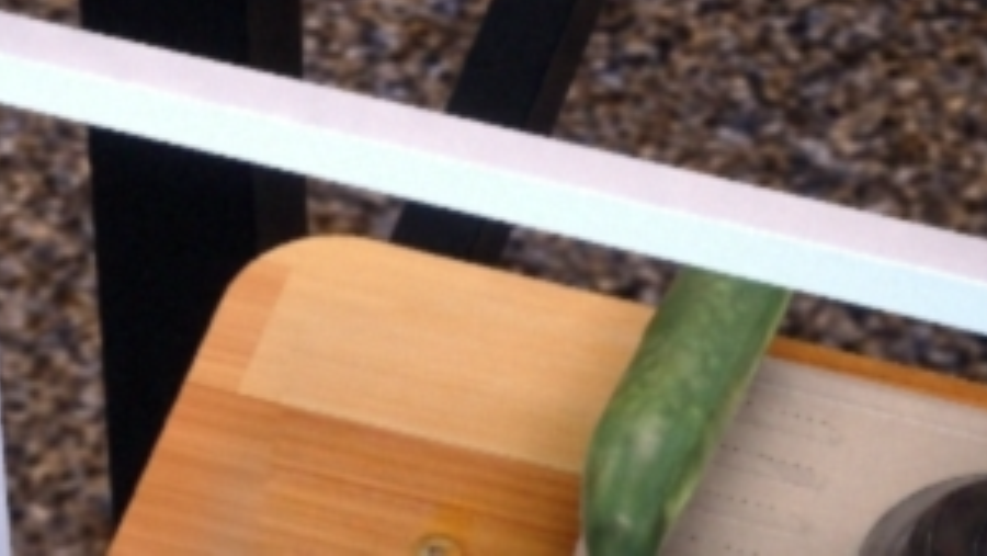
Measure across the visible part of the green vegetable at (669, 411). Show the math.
True size ≈ 1.9 cm
Edge pixels: (615, 385), (723, 438)
Size in pixels = √((723 − 615)² + (438 − 385)²) = 120 px
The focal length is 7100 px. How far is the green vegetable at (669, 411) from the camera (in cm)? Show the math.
Depth = focal length × true size / size in pixels = 7100 × 1.9 / 120 = 112.4 cm
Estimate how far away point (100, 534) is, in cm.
182.0
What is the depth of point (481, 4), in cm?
194.6
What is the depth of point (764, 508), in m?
1.122
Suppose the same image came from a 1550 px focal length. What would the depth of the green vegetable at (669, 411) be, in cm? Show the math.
Depth = focal length × true size / size in pixels = 1550 × 1.9 / 120 = 24.5 cm
